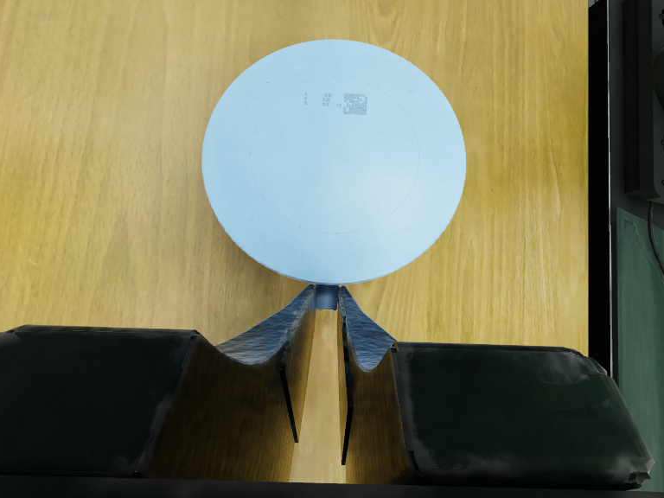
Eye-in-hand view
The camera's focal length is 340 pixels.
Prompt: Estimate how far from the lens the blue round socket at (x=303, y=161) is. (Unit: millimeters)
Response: 135 mm

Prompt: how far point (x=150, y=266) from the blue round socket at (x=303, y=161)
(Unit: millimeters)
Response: 102 mm

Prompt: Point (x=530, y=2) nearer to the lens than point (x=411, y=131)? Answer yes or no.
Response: no

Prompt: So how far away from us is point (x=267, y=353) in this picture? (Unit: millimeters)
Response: 68 mm

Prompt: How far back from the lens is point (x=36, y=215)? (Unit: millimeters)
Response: 167 mm

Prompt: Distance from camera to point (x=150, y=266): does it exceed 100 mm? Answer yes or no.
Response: yes

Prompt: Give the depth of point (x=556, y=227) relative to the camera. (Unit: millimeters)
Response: 258 mm

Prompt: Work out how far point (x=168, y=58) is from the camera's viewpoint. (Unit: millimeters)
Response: 190 mm

